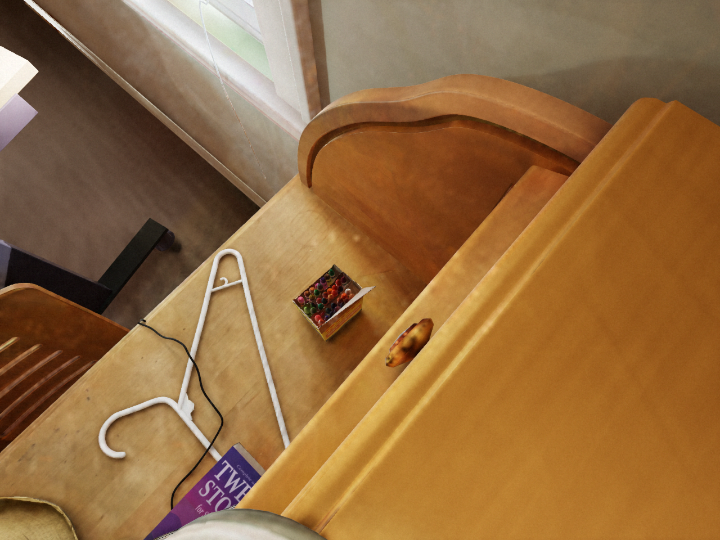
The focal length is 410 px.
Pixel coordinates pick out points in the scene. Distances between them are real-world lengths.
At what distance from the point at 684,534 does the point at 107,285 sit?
1.42m

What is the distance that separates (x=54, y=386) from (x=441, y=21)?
855 mm

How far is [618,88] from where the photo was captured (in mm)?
268

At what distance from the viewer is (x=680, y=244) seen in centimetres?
19.0

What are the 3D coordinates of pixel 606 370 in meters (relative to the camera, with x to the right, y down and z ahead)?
(0.104, 0.042, 0.173)

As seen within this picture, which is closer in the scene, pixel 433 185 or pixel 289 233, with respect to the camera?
pixel 433 185

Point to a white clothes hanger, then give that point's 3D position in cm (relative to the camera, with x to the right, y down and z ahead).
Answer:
(256, 331), at (-14.9, 8.8, 58.9)

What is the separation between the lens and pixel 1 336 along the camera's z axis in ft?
1.99

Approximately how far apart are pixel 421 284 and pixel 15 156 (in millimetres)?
1679

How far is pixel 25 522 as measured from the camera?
509mm

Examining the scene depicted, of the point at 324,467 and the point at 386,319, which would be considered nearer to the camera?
the point at 324,467

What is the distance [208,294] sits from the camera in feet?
1.99

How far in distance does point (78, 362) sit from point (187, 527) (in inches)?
29.69

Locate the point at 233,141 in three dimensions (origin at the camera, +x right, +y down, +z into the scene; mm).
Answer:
(-327, -333, 1062)

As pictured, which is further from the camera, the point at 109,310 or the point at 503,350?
the point at 109,310

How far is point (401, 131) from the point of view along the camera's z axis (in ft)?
1.17

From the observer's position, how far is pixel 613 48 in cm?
25.2

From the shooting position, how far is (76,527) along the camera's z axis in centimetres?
52.2
